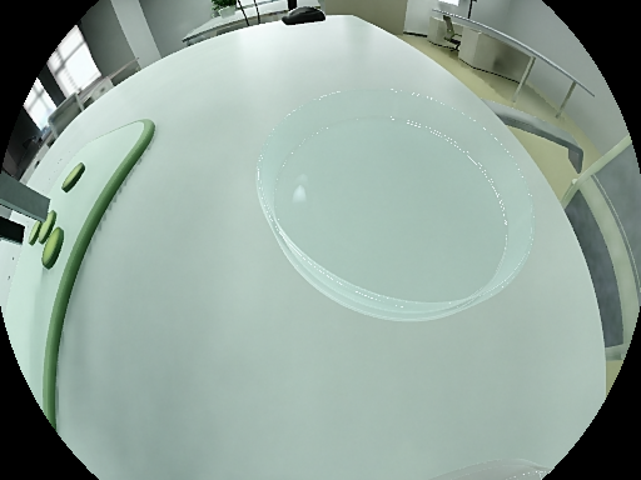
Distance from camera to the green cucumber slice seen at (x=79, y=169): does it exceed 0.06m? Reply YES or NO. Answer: YES
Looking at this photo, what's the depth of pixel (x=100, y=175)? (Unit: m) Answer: Looks like 0.102m.
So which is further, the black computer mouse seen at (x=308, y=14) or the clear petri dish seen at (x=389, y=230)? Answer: The black computer mouse, it's more distant.
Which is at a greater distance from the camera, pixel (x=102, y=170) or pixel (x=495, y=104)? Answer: Pixel (x=495, y=104) is deeper.
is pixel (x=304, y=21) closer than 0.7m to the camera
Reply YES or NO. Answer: YES
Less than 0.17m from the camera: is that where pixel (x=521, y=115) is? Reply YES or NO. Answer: NO
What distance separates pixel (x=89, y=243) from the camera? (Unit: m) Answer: About 0.083m.
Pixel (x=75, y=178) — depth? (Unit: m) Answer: 0.106m, roughly.
